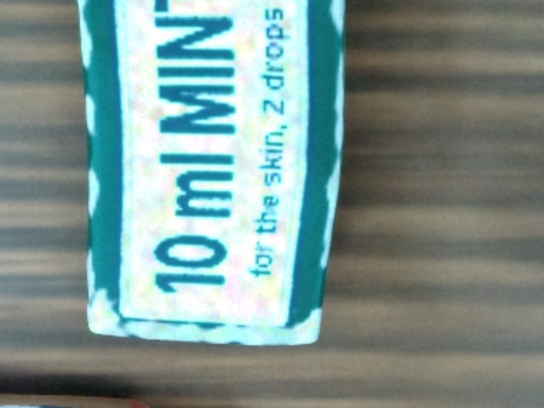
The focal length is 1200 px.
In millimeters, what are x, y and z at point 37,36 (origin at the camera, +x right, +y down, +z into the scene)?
(-32, -23, 161)

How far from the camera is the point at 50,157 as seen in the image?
0.558ft

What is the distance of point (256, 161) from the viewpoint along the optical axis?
147 mm

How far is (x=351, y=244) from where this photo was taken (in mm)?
178

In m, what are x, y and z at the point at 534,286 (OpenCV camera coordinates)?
(0.040, 0.012, 0.182)

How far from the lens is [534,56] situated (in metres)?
0.164

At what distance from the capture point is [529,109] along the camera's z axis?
168 millimetres

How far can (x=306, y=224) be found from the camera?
0.150 m

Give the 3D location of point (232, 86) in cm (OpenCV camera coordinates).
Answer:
(-0.5, -1.4, 14.2)

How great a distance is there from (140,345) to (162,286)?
0.111 feet

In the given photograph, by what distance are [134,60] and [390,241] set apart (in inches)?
2.16

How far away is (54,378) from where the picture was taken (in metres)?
0.188

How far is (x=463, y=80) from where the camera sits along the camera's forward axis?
16.6 centimetres

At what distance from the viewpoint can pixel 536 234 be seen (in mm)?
177
